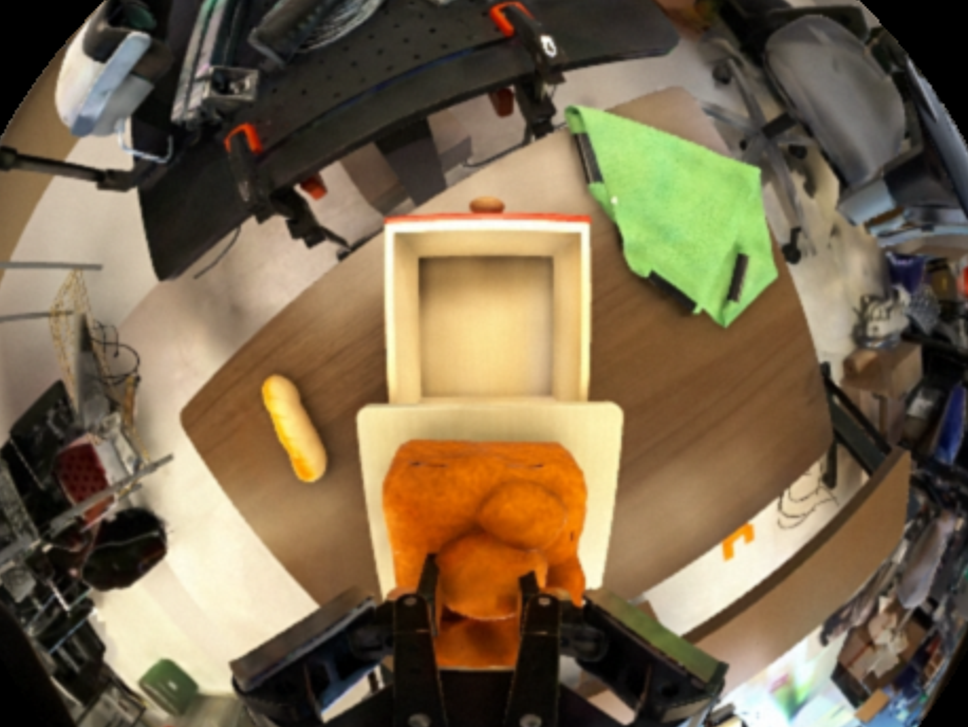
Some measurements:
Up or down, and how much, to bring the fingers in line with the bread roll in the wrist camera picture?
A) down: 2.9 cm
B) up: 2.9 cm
B)
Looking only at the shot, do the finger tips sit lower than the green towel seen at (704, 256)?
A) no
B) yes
B)
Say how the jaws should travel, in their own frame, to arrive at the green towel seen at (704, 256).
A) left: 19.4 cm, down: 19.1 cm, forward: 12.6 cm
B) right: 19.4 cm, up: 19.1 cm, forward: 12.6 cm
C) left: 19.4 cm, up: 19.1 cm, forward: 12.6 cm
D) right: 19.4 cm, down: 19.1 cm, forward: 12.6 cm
B)
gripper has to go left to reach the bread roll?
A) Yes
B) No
A)
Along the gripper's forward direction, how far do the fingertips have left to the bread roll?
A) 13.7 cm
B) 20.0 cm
A)
